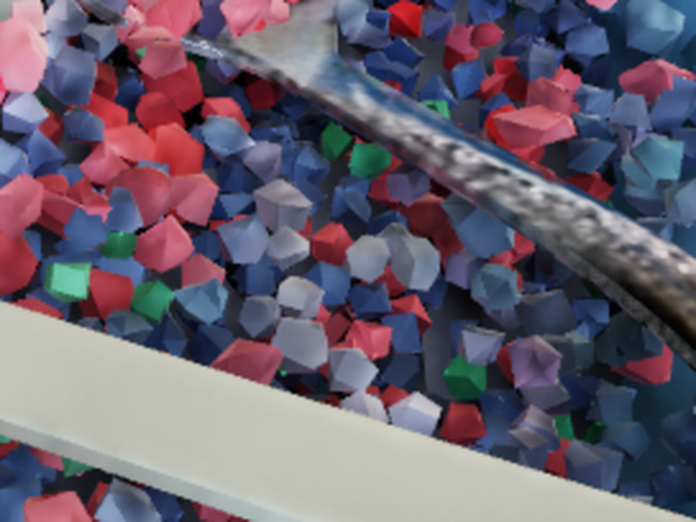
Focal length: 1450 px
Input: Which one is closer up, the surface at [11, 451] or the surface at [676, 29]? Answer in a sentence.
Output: Between the surface at [676, 29] and the surface at [11, 451], the nearer to the camera turns out to be the surface at [11, 451].
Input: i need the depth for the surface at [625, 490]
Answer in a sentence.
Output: The camera is separated from the surface at [625, 490] by 135 mm.
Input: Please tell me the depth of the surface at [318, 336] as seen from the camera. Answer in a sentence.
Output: From the look of it, the surface at [318, 336] is 135 mm from the camera.
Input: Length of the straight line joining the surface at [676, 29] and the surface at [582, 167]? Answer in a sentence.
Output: The estimated distance from the surface at [582, 167] to the surface at [676, 29] is 26 mm.
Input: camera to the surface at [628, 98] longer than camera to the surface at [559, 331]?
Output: Yes
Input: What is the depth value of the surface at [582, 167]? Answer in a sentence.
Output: Measured from the camera, the surface at [582, 167] is 159 mm away.
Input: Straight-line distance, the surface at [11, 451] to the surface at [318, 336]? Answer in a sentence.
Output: The direct distance between the surface at [11, 451] and the surface at [318, 336] works out to 30 mm.
